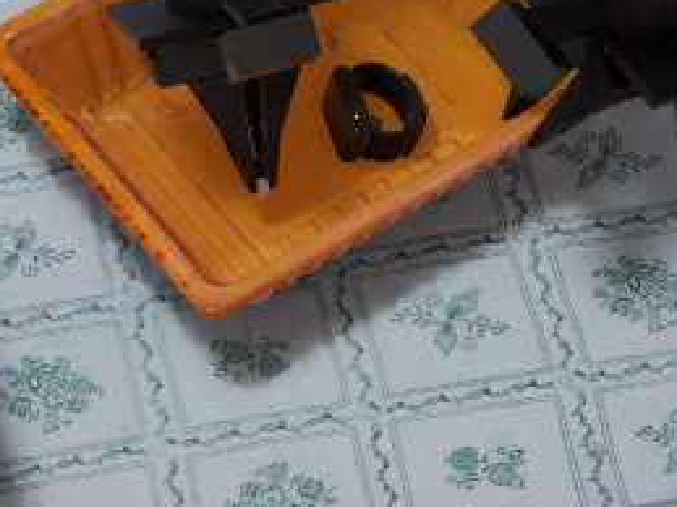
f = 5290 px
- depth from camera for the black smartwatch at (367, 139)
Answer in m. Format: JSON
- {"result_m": 2.64}
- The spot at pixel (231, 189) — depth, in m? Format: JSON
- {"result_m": 2.65}
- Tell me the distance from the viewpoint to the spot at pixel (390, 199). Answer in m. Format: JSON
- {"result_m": 2.57}
